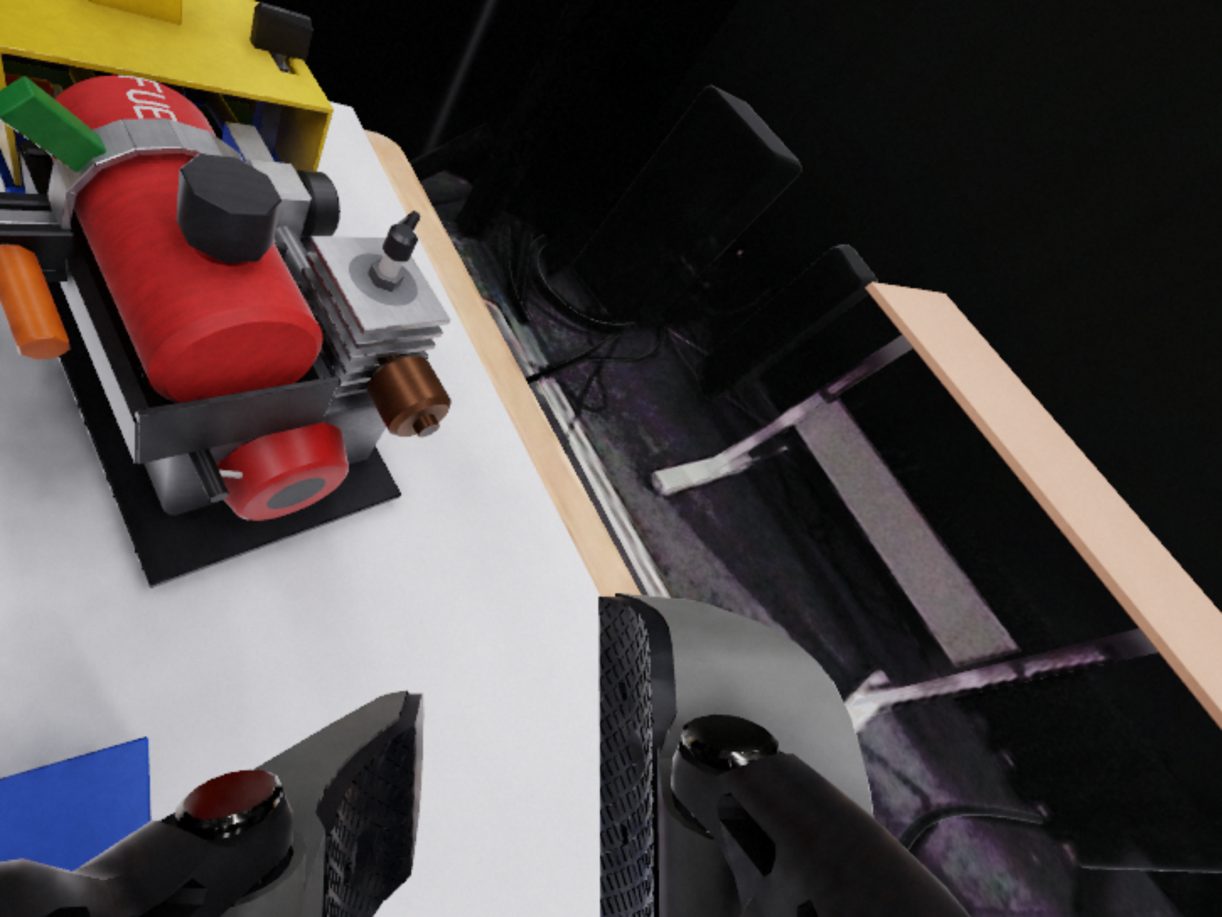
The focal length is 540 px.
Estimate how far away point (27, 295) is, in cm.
19.5
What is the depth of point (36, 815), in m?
0.158
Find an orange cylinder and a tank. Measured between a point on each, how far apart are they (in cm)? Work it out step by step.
Orange cylinder: pixel (24, 290), depth ≈ 19.5 cm
Tank: pixel (221, 267), depth ≈ 19.7 cm
Difference across the image ≈ 7.0 cm
Depth difference = 19.7 - 19.5 = 0.2 cm
Total distance = √(difference across the image² + depth difference²) = √(7.0² + 0.2²) = 7.0 cm
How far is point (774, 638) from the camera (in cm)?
6.1
